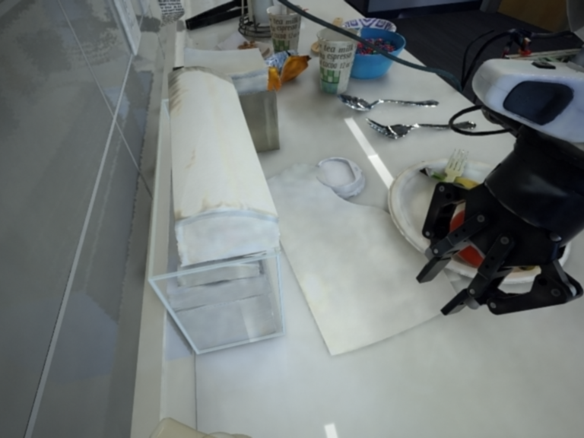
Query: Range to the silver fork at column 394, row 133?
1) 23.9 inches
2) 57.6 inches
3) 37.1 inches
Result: 1
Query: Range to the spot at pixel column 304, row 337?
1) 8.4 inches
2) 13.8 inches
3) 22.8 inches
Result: 2
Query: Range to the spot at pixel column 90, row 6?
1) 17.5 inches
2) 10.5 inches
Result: 2
